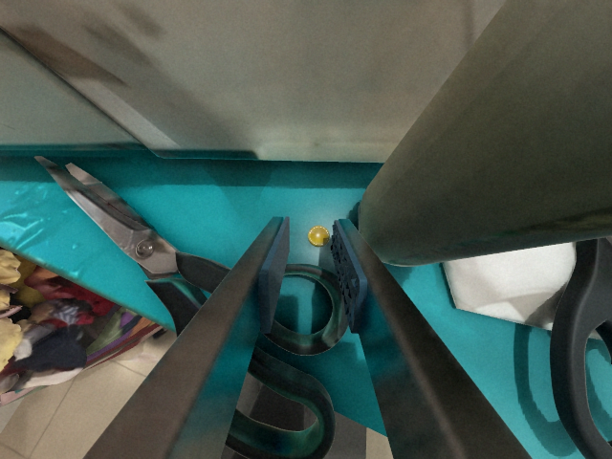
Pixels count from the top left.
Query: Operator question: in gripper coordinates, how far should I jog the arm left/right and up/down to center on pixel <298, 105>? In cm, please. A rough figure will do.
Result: Left: 1 cm, then up: 6 cm
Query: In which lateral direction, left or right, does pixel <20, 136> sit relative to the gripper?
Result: Left
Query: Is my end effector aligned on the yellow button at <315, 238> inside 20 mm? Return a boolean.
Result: True
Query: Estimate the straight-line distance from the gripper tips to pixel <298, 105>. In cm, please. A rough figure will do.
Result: 6 cm
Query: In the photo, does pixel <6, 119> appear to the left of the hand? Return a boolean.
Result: True
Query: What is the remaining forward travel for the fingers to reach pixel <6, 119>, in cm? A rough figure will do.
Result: 1 cm
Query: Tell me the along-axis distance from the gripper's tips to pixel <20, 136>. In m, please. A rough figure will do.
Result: 0.02 m
